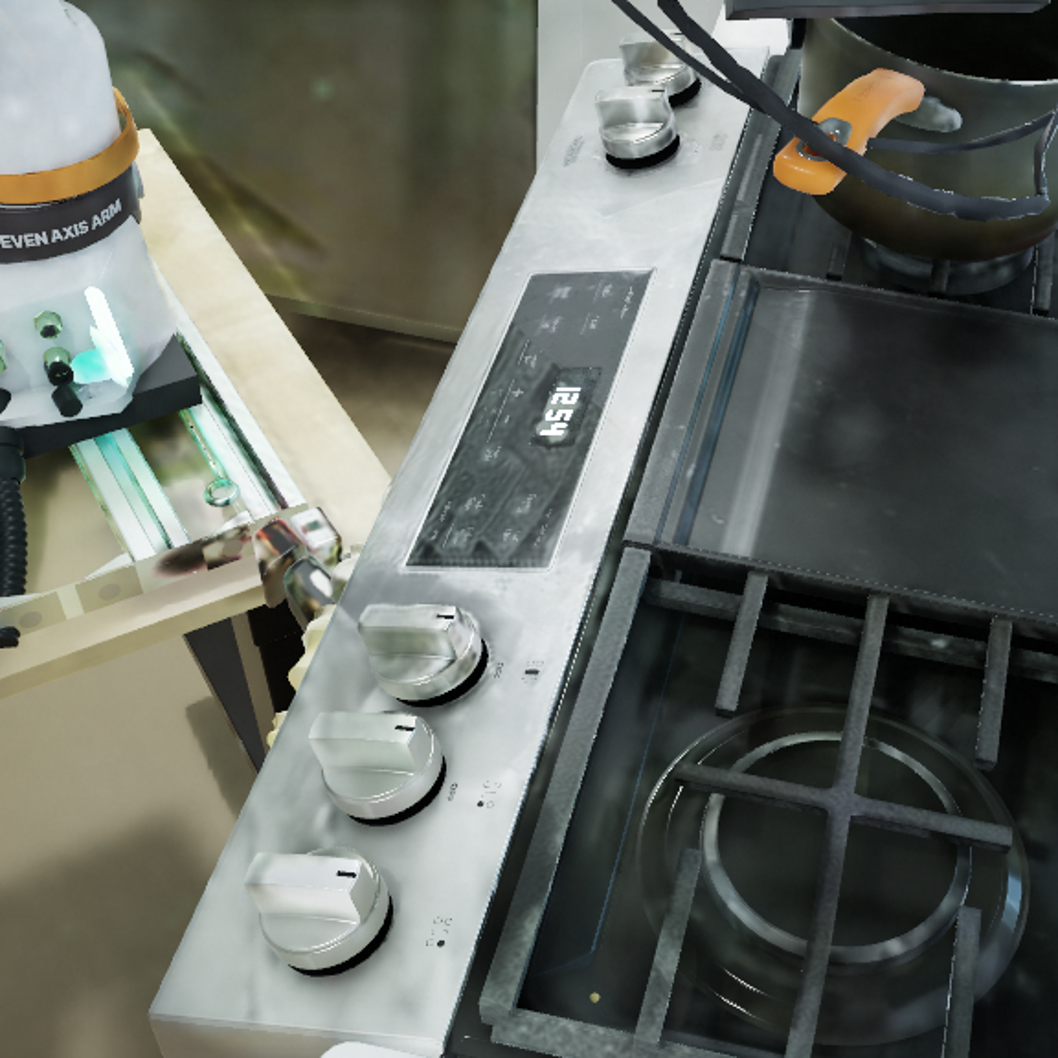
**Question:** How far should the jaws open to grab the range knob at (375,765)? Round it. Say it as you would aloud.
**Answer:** five centimetres

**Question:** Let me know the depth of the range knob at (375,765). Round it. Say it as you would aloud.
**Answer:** seventy-five centimetres

